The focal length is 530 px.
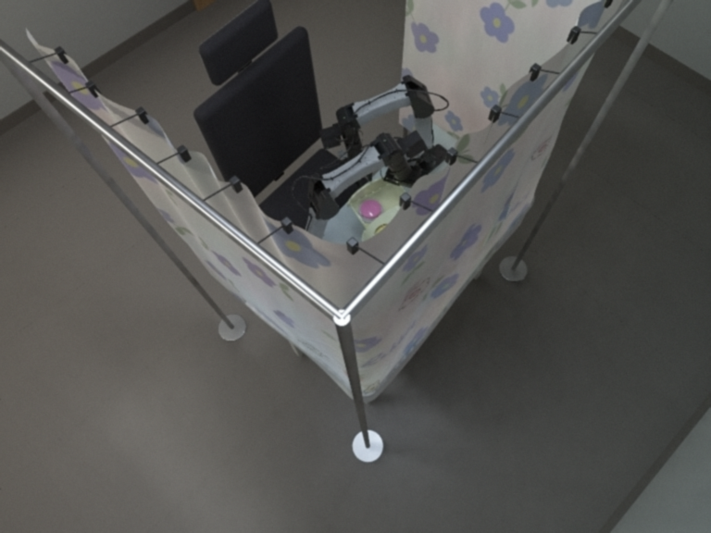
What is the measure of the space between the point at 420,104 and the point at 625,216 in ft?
5.440

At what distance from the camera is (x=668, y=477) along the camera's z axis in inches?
81.98

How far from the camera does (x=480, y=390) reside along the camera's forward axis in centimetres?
245.0

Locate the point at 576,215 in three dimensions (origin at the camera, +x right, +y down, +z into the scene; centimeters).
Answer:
(116.2, -27.0, 279.8)

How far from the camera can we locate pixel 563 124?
9.964ft

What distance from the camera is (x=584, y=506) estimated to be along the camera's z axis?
88.14 inches

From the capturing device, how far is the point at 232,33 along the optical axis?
166.1 cm

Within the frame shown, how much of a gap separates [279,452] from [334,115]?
1.896 metres

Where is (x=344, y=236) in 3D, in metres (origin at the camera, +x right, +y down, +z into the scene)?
(-0.039, -0.112, 1.971)

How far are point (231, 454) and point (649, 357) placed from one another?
1.973 metres

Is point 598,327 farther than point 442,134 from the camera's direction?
Yes

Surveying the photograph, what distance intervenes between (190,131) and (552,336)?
7.525ft

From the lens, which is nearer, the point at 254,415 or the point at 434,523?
the point at 434,523

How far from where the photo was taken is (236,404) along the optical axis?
2470 millimetres

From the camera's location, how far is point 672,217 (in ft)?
9.084

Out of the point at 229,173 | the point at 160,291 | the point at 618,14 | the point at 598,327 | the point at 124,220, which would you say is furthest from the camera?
the point at 124,220

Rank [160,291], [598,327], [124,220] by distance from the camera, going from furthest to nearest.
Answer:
[124,220]
[160,291]
[598,327]

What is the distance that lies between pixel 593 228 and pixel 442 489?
1520 mm

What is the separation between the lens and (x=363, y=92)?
10.464ft

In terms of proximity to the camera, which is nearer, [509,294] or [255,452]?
[255,452]

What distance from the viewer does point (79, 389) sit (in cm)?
253.0

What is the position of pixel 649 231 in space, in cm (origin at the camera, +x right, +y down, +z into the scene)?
(151.6, -17.9, 274.2)

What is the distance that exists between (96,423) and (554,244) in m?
2.388
